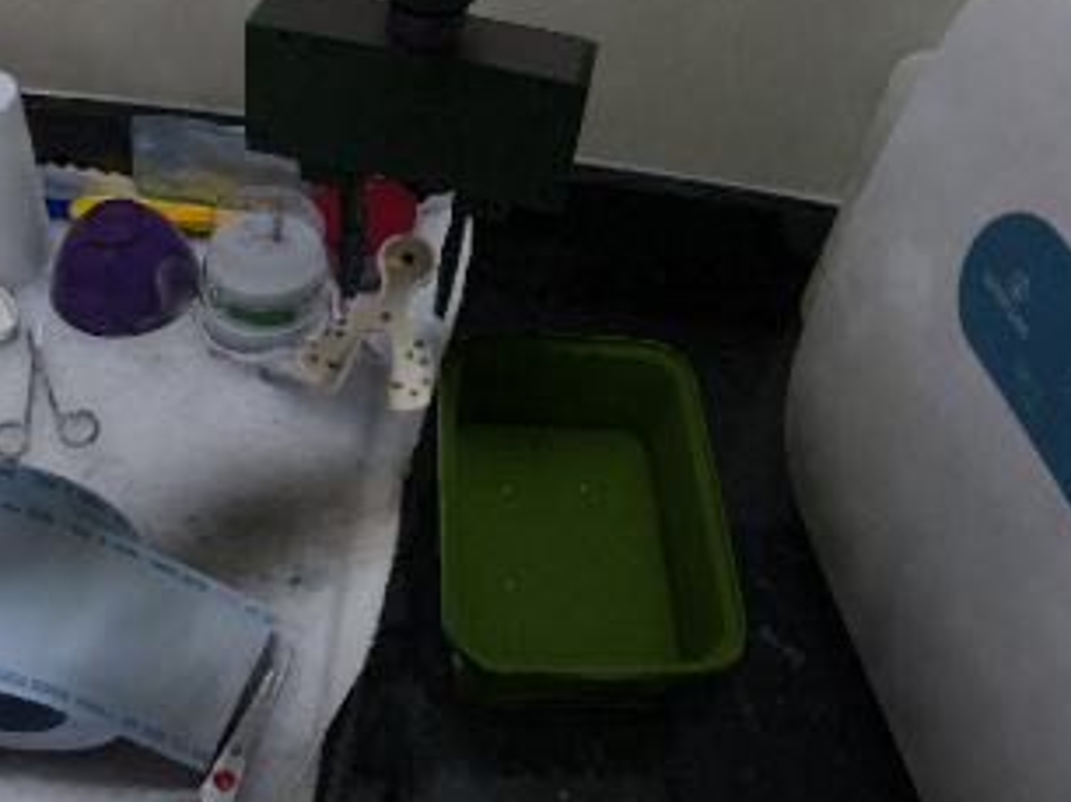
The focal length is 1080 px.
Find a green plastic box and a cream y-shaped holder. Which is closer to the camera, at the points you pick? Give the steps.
Green plastic box: at (547, 453), depth ≈ 66.6 cm
Cream y-shaped holder: at (386, 309), depth ≈ 55.1 cm
Compare the depths: 55.1 < 66.6
Closer to the camera: cream y-shaped holder
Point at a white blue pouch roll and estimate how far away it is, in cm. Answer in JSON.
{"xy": [68, 625], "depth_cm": 42.8}
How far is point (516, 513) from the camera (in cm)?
63.0
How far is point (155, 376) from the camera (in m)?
0.682
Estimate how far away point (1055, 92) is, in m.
0.395
